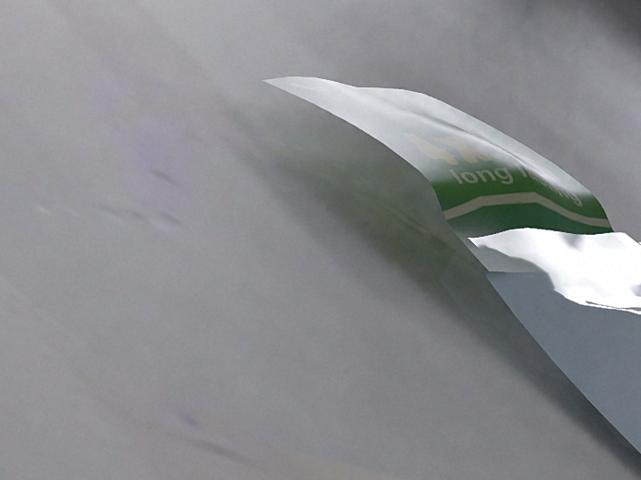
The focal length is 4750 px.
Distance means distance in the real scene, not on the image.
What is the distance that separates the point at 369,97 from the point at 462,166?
26 millimetres

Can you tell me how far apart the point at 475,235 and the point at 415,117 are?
0.102ft

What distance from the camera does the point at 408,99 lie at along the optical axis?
68.6cm

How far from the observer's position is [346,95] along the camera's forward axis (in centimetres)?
66.9

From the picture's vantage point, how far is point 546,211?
66.6 centimetres

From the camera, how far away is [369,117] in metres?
0.661

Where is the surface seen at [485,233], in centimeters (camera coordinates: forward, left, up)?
(65.0, -2.3, 0.1)

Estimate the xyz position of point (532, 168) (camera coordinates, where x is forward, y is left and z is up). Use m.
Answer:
(0.679, -0.030, 0.010)

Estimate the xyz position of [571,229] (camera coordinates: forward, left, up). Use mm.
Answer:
(672, -35, 2)

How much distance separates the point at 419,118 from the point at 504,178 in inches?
0.72

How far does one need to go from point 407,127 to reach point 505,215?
1.9cm

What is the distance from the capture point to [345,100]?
2.182 feet

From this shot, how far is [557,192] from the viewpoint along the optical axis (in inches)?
26.55

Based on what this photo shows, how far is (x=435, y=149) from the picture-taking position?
65.7 centimetres

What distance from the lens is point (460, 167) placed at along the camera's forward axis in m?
0.655

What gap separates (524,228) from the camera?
2.160ft

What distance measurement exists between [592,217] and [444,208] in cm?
4.2

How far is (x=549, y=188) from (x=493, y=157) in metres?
0.012
